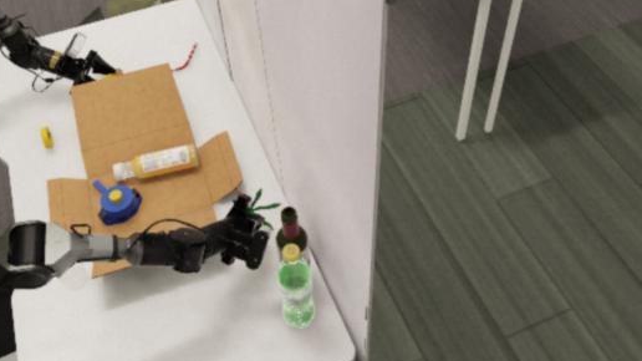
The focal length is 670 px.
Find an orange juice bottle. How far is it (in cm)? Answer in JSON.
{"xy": [149, 162], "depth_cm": 152.6}
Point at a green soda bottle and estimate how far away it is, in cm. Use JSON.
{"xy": [300, 285], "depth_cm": 118.0}
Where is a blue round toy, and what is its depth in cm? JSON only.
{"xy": [117, 198], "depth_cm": 145.5}
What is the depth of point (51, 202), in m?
1.470
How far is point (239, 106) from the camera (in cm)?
170.7
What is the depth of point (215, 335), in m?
1.301
